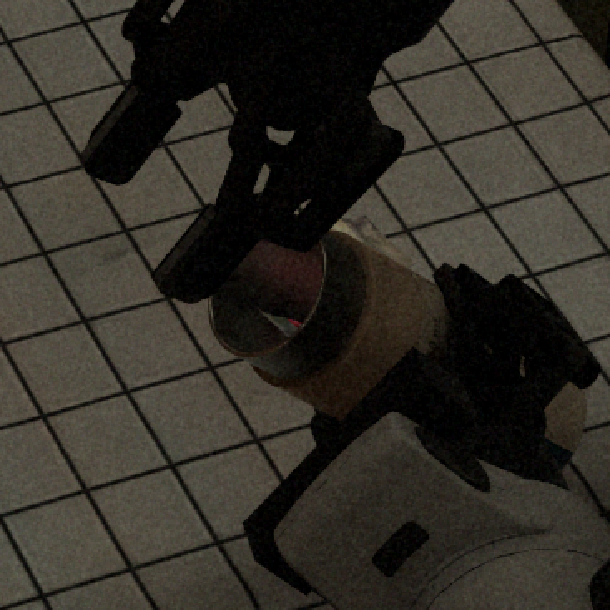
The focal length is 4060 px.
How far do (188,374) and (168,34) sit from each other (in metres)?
0.26

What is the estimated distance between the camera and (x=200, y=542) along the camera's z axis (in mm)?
1654

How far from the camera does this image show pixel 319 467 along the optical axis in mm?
1423

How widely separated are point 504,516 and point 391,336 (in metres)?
0.15

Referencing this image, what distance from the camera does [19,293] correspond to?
175.9 cm

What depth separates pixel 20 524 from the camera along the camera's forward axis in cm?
165.8

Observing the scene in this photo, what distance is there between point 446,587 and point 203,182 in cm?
46.6

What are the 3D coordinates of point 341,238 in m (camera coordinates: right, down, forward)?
(0.014, -0.025, 1.535)

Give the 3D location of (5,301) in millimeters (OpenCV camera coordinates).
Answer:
(-129, -1, 1755)

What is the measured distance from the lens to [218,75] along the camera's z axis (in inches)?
57.37

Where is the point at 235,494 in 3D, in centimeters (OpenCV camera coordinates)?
(-2.9, 7.8, 167.4)

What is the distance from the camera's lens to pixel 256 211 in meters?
1.42

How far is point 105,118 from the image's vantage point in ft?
4.92

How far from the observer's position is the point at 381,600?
139.9 cm

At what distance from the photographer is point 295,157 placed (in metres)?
1.44

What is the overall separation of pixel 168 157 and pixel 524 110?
16.7 centimetres

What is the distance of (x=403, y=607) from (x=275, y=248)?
0.20 m
